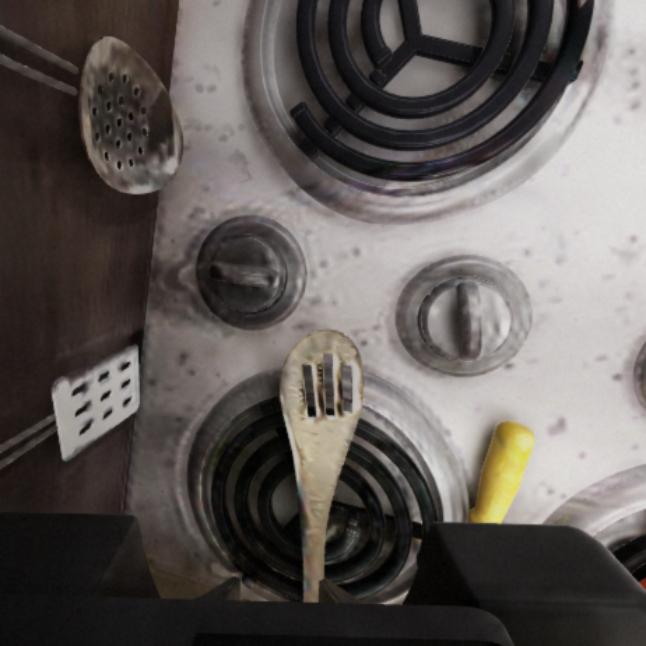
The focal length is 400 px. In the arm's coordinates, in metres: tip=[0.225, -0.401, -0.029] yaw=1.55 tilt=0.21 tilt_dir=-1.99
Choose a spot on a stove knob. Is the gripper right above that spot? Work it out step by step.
Stove knob: pixel (446, 313)
Going straight down, the gripper lands at: (303, 492)
Offset right in the image ≈ 0.057 m
Offset up in the image ≈ 0.092 m
Image right, in the arm's axes = (cos(yaw), sin(yaw)) = (cos(1.55), sin(1.55)) = (0.021, 1.000)
Image up, in the arm's axes = (-sin(yaw), cos(yaw)) = (-1.000, 0.021)
Move = offset right × image right + offset up × image up = 0.057 × (0.021, 1.000) + 0.092 × (-1.000, 0.021) = (-0.091, 0.059) m
Target = tip + move = (0.225, -0.401) + (-0.091, 0.059) = (0.134, -0.342) m
Distance to move = √((-0.091)² + 0.059²) = 0.108 m
Lined up (within 0.02 m)? 0.108 ≥ 0.02, so no
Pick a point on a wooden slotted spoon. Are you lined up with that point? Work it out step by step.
Wooden slotted spoon: pixel (309, 434)
Going straight down, the gripper lands at: (303, 492)
Offset right in the image ≈ 0.003 m
Offset up in the image ≈ 0.037 m
Image right, in the arm's axes = (cos(yaw), sin(yaw)) = (cos(1.55), sin(1.55)) = (0.021, 1.000)
Image up, in the arm's axes = (-sin(yaw), cos(yaw)) = (-1.000, 0.021)
Move = offset right × image right + offset up × image up = 0.003 × (0.021, 1.000) + 0.037 × (-1.000, 0.021) = (-0.037, 0.004) m
Target = tip + move = (0.225, -0.401) + (-0.037, 0.004) = (0.188, -0.397) m
Distance to move = √((-0.037)² + 0.004²) = 0.037 m
Lined up (within 0.02 m)? 0.037 ≥ 0.02, so no
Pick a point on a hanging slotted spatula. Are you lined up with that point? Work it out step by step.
Hanging slotted spatula: pixel (98, 428)
Going straight down, the gripper lands at: (303, 492)
Offset right in the image ≈ -0.076 m
Offset up in the image ≈ 0.045 m
Image right, in the arm's axes = (cos(yaw), sin(yaw)) = (cos(1.55), sin(1.55)) = (0.021, 1.000)
Image up, in the arm's axes = (-sin(yaw), cos(yaw)) = (-1.000, 0.021)
Move = offset right × image right + offset up × image up = -0.076 × (0.021, 1.000) + 0.045 × (-1.000, 0.021) = (-0.047, -0.075) m
Target = tip + move = (0.225, -0.401) + (-0.047, -0.075) = (0.178, -0.476) m
Distance to move = √((-0.047)² + (-0.075)²) = 0.089 m
Lined up (within 0.02 m)? 0.089 ≥ 0.02, so no
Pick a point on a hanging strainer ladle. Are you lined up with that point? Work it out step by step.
Hanging strainer ladle: pixel (167, 126)
Going straight down, the gripper lands at: (303, 492)
Offset right in the image ≈ -0.056 m
Offset up in the image ≈ 0.163 m
Image right, in the arm's axes = (cos(yaw), sin(yaw)) = (cos(1.55), sin(1.55)) = (0.021, 1.000)
Image up, in the arm's axes = (-sin(yaw), cos(yaw)) = (-1.000, 0.021)
Move = offset right × image right + offset up × image up = -0.056 × (0.021, 1.000) + 0.163 × (-1.000, 0.021) = (-0.164, -0.053) m
Target = tip + move = (0.225, -0.401) + (-0.164, -0.053) = (0.061, -0.454) m
Distance to move = √((-0.164)² + (-0.053)²) = 0.172 m
Lined up (within 0.02 m)? 0.172 ≥ 0.02, so no
